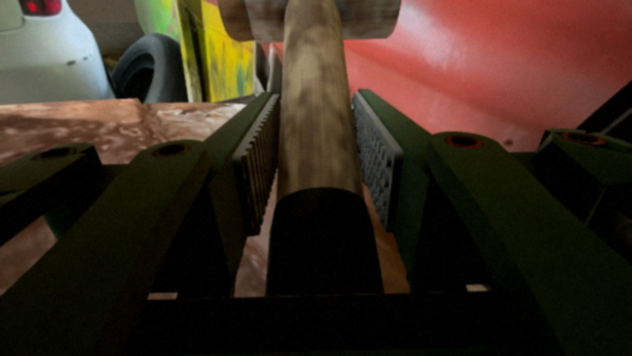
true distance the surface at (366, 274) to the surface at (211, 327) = 4.9 centimetres.
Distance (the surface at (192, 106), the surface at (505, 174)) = 32.9 centimetres.
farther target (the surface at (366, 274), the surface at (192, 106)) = The surface at (192, 106).
